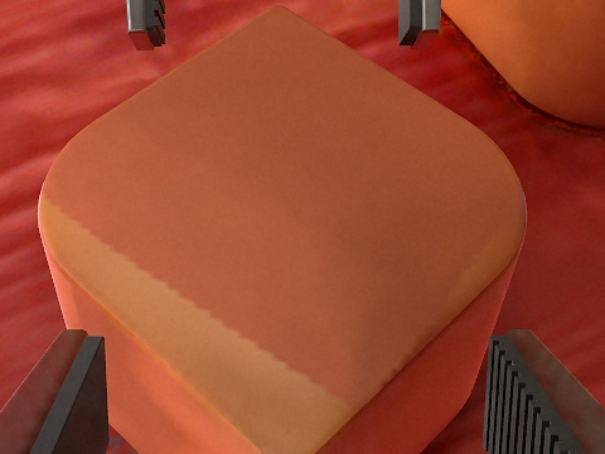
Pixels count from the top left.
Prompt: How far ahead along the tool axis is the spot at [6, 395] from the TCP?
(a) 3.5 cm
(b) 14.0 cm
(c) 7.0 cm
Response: c

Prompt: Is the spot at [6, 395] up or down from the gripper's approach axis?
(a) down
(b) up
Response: a

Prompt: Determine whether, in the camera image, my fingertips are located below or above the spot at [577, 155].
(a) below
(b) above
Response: a

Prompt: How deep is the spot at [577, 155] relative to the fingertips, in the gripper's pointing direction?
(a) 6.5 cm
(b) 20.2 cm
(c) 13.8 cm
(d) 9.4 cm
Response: c

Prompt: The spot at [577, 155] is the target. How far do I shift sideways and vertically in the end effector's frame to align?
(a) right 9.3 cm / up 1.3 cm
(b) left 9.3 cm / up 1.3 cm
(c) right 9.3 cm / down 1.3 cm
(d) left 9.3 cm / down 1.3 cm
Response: a

